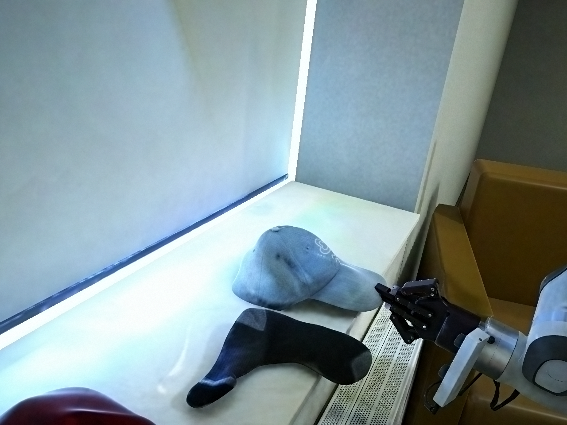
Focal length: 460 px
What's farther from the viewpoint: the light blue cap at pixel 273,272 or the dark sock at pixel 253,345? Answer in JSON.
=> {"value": "light blue cap"}
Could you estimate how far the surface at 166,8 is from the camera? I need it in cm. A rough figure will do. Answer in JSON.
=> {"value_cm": 74}
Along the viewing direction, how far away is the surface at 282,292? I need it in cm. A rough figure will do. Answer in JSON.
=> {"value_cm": 78}
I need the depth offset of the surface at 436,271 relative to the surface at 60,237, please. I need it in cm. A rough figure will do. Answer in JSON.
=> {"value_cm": 62}
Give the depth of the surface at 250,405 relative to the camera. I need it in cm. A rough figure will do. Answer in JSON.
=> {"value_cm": 60}
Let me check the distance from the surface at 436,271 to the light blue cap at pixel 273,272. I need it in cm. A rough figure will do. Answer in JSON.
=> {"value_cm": 68}
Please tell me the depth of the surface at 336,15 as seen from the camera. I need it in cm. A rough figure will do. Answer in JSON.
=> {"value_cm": 122}
